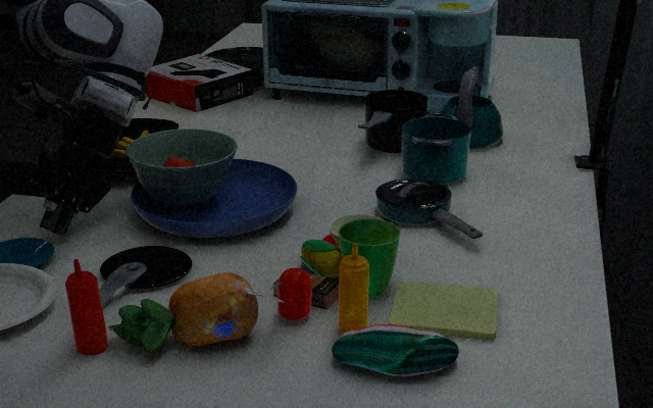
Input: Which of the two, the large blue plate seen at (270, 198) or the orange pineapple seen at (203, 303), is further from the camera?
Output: The large blue plate is deeper.
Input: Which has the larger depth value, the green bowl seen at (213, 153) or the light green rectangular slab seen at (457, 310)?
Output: I'd go with the green bowl.
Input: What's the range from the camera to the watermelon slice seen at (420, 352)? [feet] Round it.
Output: Depth: 3 feet.
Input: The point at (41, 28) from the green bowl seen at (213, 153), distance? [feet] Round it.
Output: It comes to 1 foot.
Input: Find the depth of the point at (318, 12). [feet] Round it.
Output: Roughly 6 feet.
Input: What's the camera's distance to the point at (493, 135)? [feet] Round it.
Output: The depth is 5 feet.
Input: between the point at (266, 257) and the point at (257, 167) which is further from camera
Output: My answer is the point at (257, 167).
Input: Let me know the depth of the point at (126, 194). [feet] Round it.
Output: The point at (126, 194) sits about 5 feet away.
